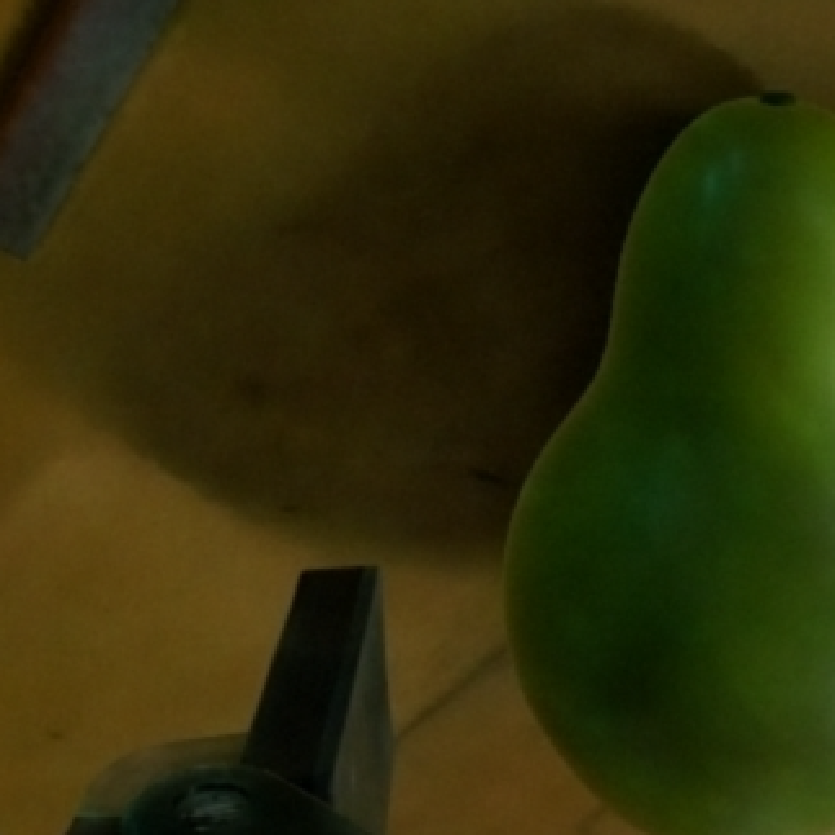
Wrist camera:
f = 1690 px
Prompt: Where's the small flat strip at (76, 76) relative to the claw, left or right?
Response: Left, that's it.

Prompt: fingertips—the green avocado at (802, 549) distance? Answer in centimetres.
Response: The green avocado at (802, 549) is 2.1cm away.

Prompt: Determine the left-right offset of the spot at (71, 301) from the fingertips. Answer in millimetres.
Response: Close to 89mm left.

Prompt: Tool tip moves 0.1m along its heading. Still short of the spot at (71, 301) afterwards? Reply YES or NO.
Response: NO.

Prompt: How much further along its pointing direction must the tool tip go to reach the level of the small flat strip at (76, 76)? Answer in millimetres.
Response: Around 53mm to go.

